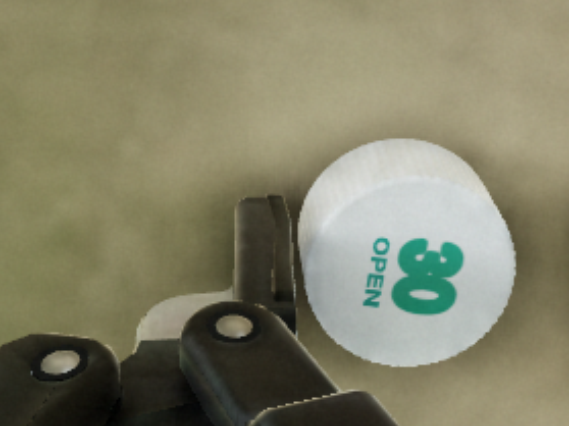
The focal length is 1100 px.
What's the distance to the surface at (151,100) from the camera position? (in cm)
15.8 centimeters

What's the distance to the white bottle cap @ (370,263) from the camera position? (in cm)
15.3 centimeters

What's the distance to the surface at (215,123) from the camera position? (in cm)
16.0 centimeters

What's the distance to the surface at (52,70) from the camera position? (in cm)
15.6 centimeters

What's the distance to the surface at (327,247) from the camera position? (in cm)
15.2 centimeters

What's the distance to the surface at (453,363) from the camera position? (in cm)
17.8 centimeters

